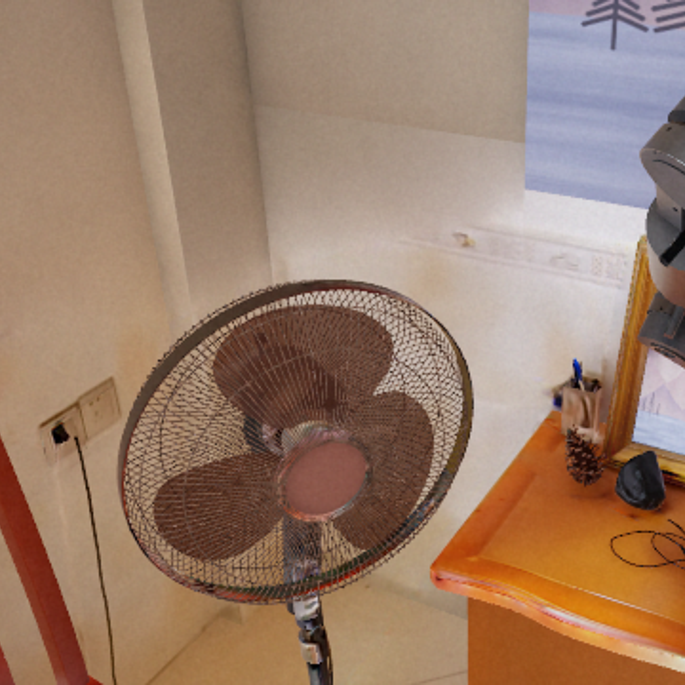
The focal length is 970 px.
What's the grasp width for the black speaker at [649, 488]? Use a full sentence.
The physical width of the black speaker at [649, 488] comes out to 8 centimetres.
